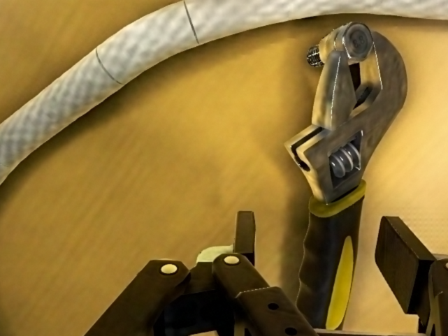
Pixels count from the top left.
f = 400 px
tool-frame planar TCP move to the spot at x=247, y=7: Left: 2.9 centimeters, up: 8.6 centimeters.
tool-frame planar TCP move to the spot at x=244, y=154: Left: 3.0 centimeters, up: 2.5 centimeters.
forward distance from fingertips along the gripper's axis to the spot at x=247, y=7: 0.7 centimeters.
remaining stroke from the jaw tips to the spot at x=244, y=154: 2.8 centimeters.
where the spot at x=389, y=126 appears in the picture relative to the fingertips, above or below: Above.
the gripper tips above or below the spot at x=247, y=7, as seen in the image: Below.
